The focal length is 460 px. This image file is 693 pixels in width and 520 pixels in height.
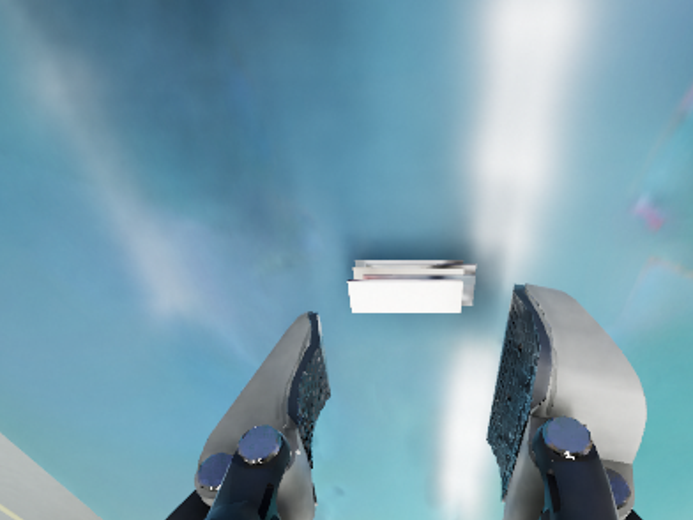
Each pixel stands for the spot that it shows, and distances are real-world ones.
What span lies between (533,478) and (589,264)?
0.270 ft

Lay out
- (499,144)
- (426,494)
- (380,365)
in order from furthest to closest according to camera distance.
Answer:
(426,494)
(380,365)
(499,144)

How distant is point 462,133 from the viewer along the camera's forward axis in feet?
0.385

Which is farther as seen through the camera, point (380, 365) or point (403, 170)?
point (380, 365)

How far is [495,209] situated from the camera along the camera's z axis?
0.421ft

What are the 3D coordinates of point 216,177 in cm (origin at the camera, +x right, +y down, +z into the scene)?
(-3.4, -2.1, 13.5)

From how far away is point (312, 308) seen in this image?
16.1cm

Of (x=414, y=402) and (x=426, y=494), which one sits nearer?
(x=414, y=402)

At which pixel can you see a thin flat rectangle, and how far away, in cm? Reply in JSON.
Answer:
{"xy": [370, 292], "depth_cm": 13.6}

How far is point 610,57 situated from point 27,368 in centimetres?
23.7

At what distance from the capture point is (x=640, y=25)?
98 mm

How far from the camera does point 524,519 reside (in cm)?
8.3

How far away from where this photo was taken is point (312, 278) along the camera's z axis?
0.153m

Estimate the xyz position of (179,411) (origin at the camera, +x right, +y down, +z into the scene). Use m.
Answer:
(-0.075, 0.072, 0.213)

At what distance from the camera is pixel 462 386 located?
178 mm

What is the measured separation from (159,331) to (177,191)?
0.065 metres

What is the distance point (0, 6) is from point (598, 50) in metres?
0.131

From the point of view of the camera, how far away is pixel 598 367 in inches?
3.01
